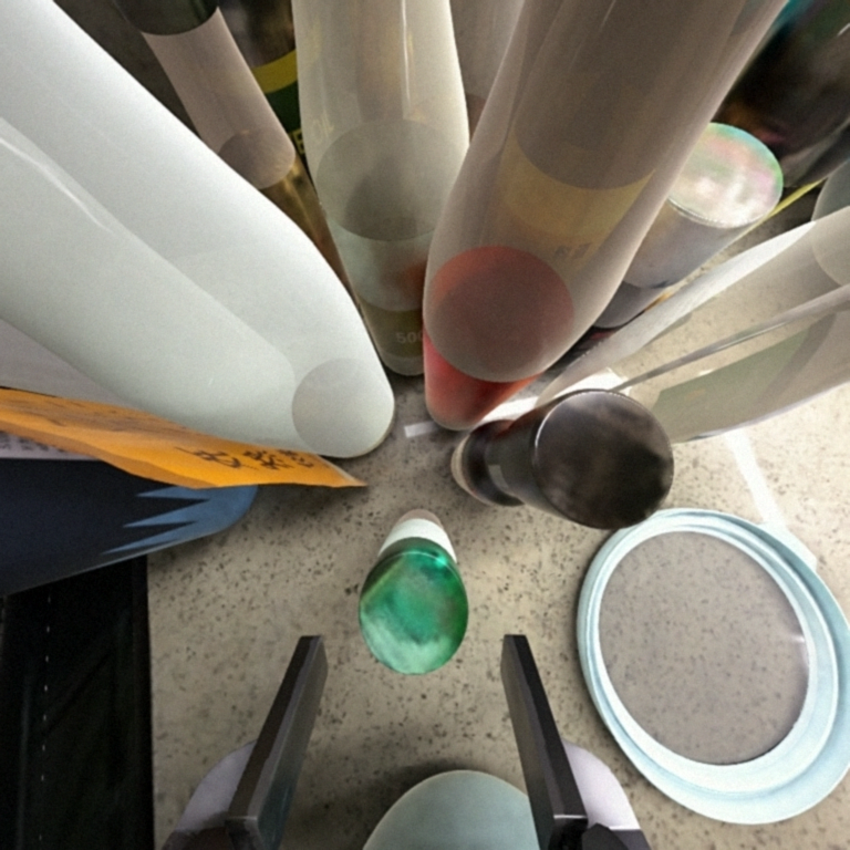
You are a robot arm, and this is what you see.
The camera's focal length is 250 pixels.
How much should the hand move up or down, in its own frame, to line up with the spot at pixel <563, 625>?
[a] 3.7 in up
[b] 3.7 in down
b
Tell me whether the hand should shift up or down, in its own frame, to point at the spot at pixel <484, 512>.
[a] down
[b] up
a
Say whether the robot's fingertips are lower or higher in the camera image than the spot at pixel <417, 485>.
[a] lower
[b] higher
a
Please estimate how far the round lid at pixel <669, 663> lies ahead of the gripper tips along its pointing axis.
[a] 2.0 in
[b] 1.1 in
a
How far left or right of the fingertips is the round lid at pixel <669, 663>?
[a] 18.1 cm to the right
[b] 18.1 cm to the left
a
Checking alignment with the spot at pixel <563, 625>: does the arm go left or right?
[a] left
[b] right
b
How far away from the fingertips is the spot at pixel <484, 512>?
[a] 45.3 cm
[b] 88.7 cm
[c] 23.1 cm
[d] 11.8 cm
d
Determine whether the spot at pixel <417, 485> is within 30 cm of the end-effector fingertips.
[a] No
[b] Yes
b
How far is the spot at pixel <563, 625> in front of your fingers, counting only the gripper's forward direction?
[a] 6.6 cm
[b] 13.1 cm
a
